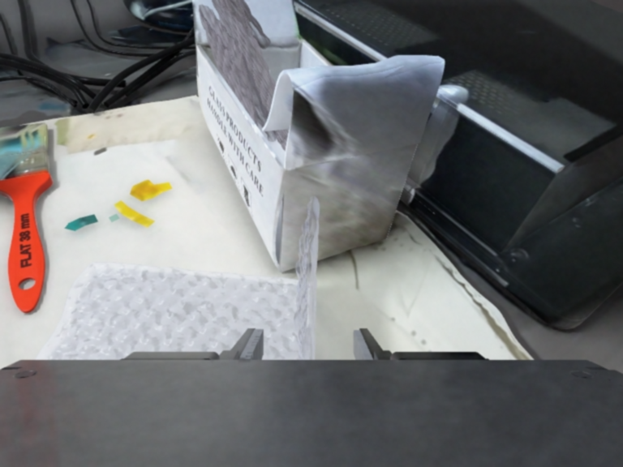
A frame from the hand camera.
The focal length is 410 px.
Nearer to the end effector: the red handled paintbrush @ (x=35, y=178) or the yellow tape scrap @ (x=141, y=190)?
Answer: the yellow tape scrap
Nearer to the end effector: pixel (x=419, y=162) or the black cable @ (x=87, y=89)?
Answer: pixel (x=419, y=162)
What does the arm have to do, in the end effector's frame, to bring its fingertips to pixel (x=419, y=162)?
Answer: 9.4 cm to the right, 10.6 cm up, 16.2 cm forward
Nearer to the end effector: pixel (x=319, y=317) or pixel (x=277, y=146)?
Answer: pixel (x=319, y=317)
